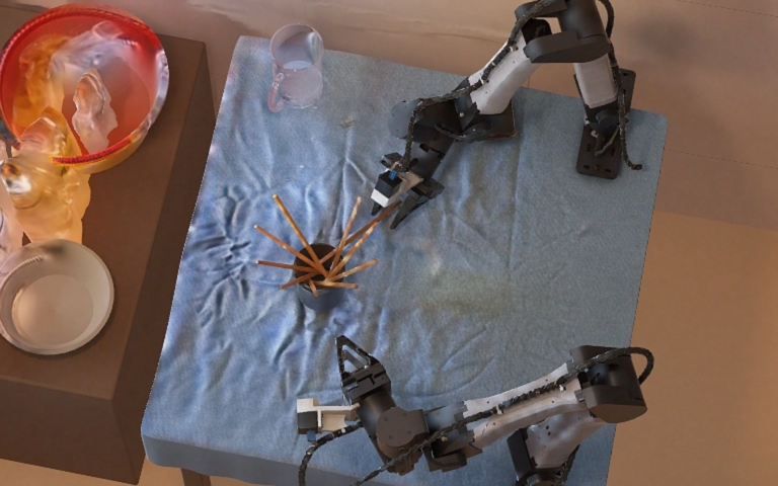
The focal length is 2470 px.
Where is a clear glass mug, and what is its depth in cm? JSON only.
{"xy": [303, 46], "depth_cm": 405.3}
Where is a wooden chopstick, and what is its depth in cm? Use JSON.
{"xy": [289, 217], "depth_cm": 383.4}
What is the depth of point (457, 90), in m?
3.82
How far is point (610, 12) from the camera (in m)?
3.73
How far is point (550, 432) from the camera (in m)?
3.64
